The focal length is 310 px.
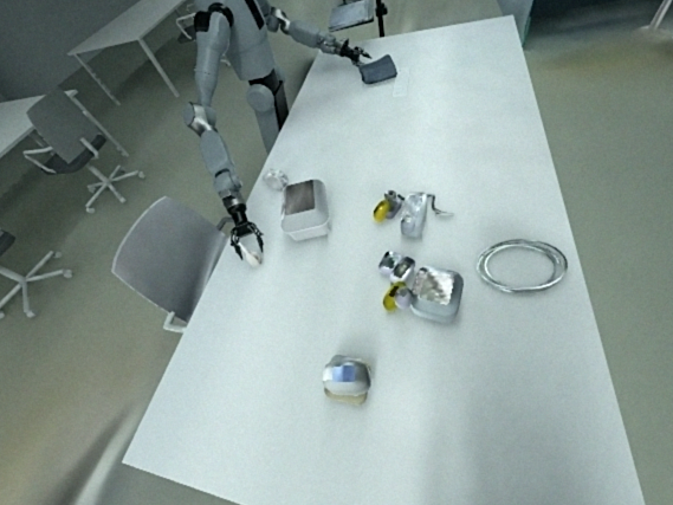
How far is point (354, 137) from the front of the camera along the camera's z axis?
1426 mm

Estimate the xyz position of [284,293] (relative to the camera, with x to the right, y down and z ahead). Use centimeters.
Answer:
(-17.7, 13.8, 103.4)

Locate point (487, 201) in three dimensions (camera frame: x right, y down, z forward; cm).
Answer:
(52.1, -17.7, 105.5)

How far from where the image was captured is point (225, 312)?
104.5 centimetres

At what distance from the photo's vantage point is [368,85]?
165.8cm

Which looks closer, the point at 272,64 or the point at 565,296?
the point at 565,296

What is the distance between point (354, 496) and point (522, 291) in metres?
0.666

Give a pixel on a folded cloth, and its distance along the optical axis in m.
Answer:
(382, 71), 1.616 m

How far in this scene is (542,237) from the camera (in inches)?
36.97

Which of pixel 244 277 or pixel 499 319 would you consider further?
pixel 244 277

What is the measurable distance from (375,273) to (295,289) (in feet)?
0.902

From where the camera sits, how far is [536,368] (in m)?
0.756

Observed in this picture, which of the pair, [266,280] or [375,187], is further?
[375,187]

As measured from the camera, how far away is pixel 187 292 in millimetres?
1296

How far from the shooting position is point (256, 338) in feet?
3.168

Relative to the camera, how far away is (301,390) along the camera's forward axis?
849 millimetres

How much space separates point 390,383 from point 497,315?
344mm

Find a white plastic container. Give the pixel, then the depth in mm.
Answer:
(309, 200), 1061 mm

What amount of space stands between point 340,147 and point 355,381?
3.436 ft
